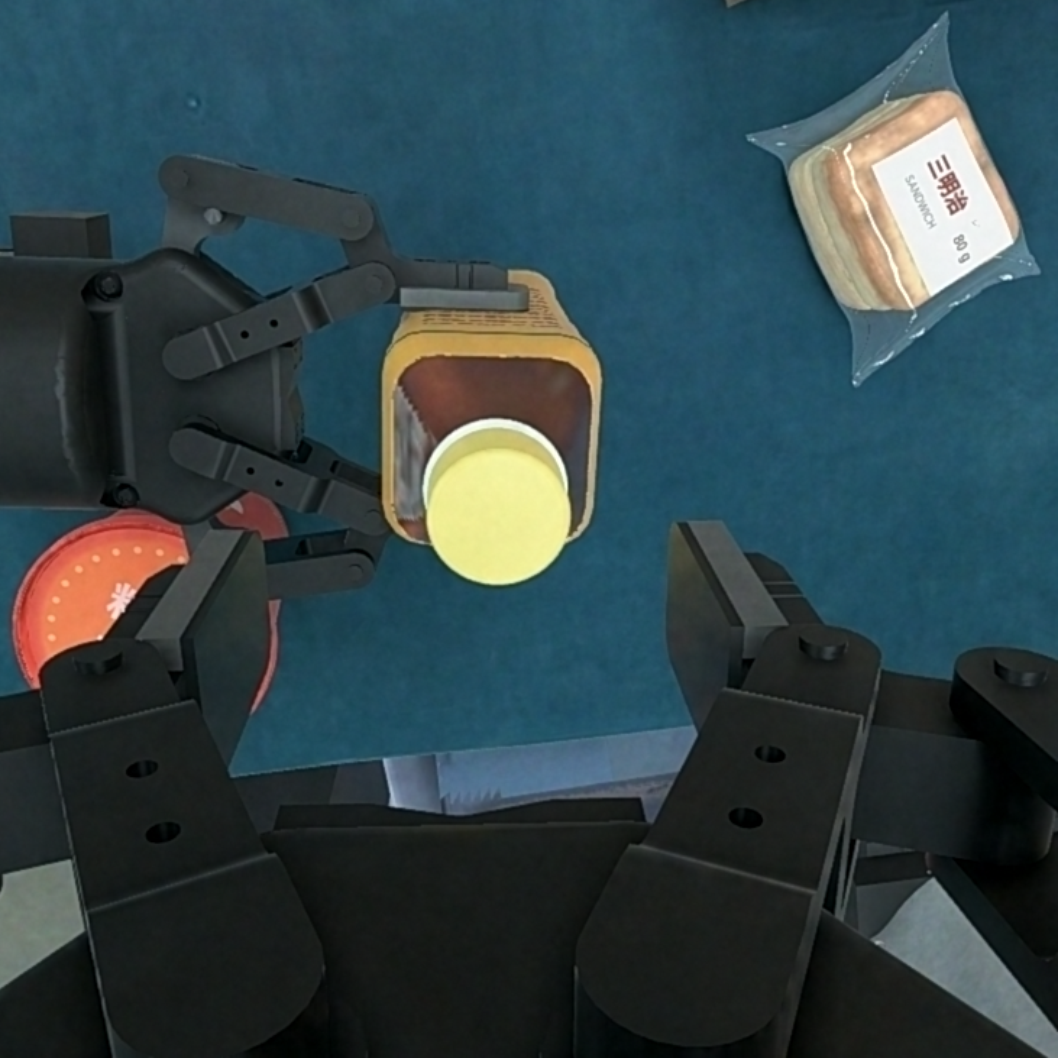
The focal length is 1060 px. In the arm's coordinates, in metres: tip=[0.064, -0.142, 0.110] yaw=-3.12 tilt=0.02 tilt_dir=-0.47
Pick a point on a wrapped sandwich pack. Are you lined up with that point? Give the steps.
Wrapped sandwich pack: pixel (856, 165)
Spot straight below the gripper: (476, 460)
Offset right in the image: about 0.163 m
Offset up in the image: about 0.046 m
Image right, in the arm's axes = (cos(yaw), sin(yaw)) = (cos(-3.12), sin(-3.12)) = (-1.000, -0.022)
Image up, in the arm's axes = (-sin(yaw), cos(yaw)) = (0.022, -1.000)
Move = offset right * image right + offset up * image up = 0.163 * (-1.000, -0.022) + 0.046 * (0.022, -1.000) = (-0.162, -0.050) m
Target = tip + move = (0.064, -0.142) + (-0.162, -0.050) = (-0.098, -0.192) m
Distance to move = sqrt((-0.162)^2 + (-0.050)^2) = 0.170 m
Lined up (within 0.02 m)? 0.170 >= 0.02, so no
